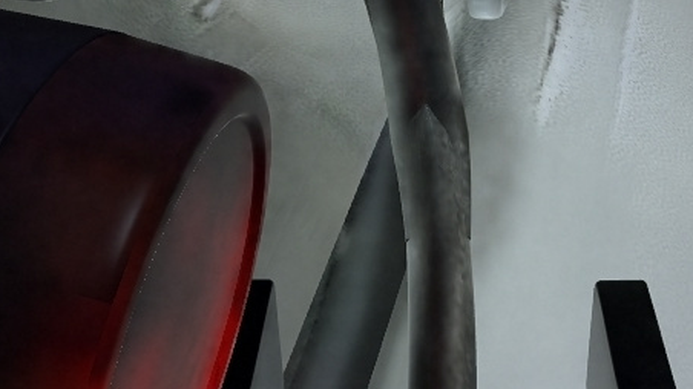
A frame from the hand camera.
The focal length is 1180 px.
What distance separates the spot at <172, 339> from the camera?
Roughly 8.5 cm from the viewpoint.
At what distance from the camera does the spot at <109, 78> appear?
It's 7.6 cm away.
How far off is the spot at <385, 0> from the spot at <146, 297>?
The distance is about 8.6 cm.
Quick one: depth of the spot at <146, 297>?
Somewhere near 7.5 cm.
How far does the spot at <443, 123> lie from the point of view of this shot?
Roughly 15.7 cm.
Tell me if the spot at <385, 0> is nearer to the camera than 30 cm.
yes
